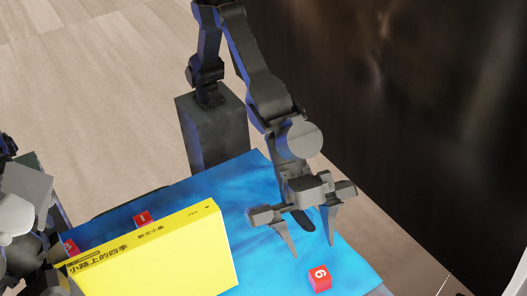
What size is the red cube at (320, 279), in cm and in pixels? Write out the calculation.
True span: about 4.1 cm
Endpoints: (316, 267), (324, 290)
Span in the image = sqrt((324 - 316)^2 + (290 - 267)^2) = 24 px
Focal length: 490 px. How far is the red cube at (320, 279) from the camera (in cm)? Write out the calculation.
Depth = focal length * true span / span in the image = 490 * 4.1 / 24 = 83.7 cm
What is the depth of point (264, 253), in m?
0.88
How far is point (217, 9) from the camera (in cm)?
83.4
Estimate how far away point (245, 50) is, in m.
0.82
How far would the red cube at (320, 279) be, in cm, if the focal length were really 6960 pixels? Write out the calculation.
Depth = focal length * true span / span in the image = 6960 * 4.1 / 24 = 1189.0 cm
